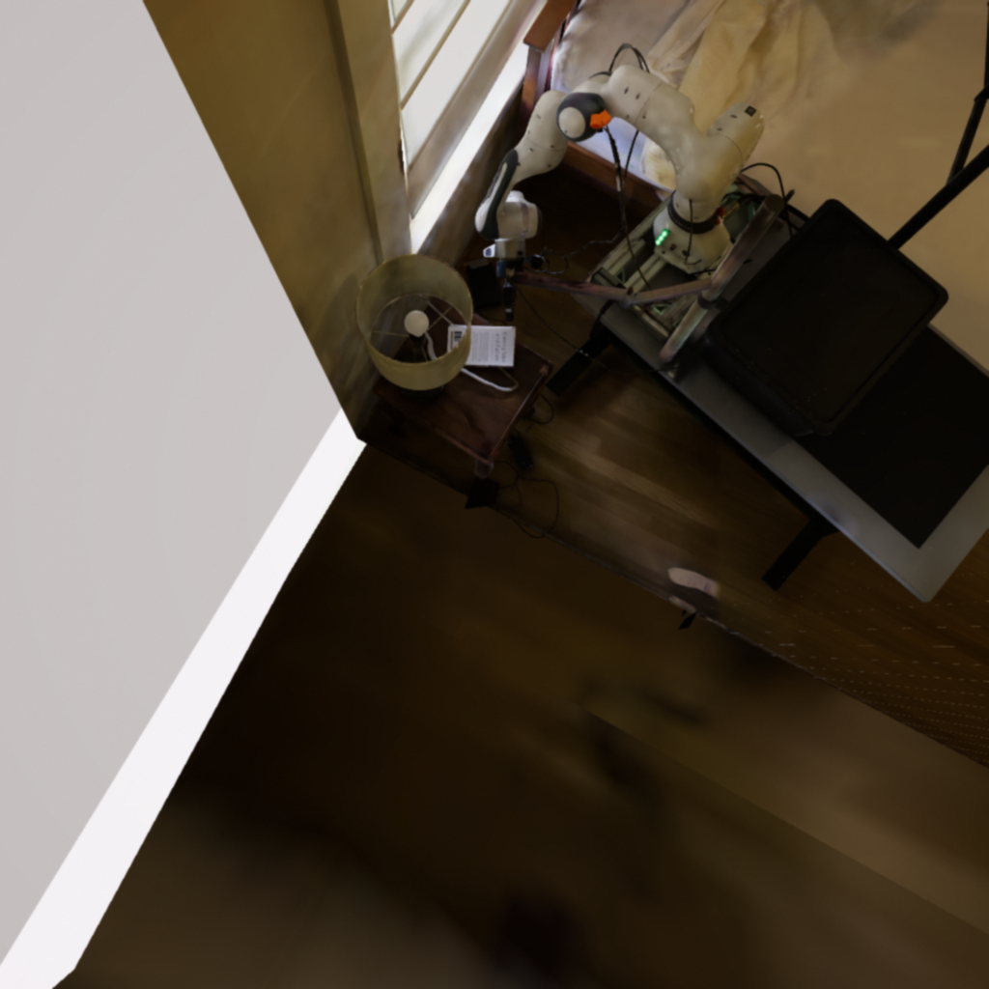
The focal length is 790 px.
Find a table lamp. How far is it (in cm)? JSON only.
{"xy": [432, 273], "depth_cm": 197.6}
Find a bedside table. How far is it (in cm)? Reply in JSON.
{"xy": [491, 416], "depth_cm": 233.9}
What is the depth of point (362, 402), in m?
2.657
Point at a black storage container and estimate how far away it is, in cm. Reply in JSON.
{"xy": [876, 320], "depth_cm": 193.9}
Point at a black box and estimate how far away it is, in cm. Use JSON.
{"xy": [479, 286], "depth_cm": 293.2}
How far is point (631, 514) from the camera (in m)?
2.838
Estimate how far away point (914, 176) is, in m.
2.198
